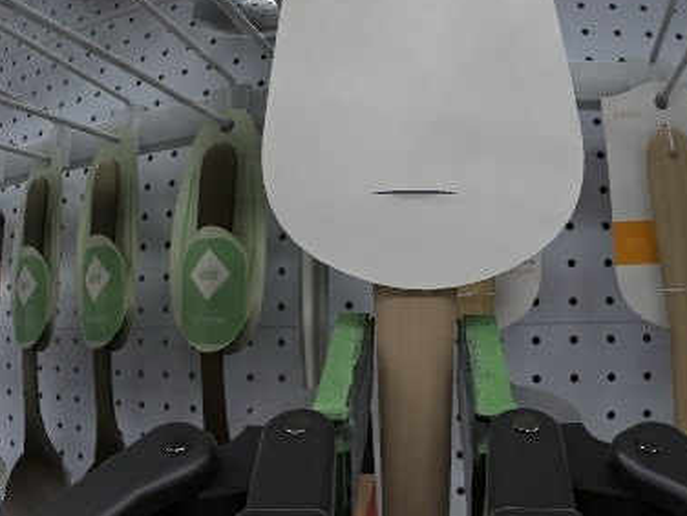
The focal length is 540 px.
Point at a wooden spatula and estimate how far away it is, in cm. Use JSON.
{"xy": [457, 121], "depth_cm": 12.1}
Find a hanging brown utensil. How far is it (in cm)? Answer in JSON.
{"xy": [211, 198], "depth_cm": 31.9}
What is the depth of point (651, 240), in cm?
28.9
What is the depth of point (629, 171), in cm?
29.3
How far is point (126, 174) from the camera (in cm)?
33.2
